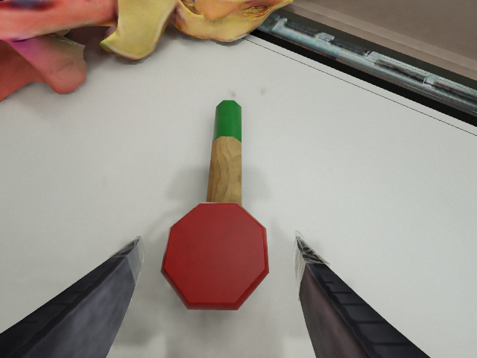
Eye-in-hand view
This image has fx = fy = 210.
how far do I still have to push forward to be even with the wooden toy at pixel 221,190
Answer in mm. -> Estimated 37 mm.
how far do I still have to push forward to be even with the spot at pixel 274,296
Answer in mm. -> Estimated 18 mm.
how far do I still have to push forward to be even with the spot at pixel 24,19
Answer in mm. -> Estimated 108 mm.
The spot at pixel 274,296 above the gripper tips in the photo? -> No.
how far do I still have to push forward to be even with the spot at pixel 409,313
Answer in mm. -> Estimated 11 mm.
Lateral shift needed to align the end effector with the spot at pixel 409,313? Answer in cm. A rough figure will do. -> About 12 cm to the right.
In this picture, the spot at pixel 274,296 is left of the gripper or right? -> Right, no doubt.
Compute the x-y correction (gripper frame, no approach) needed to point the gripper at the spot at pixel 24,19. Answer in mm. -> The gripper should go 139 mm to the left and 105 mm up.
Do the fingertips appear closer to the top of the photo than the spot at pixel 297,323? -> Yes.
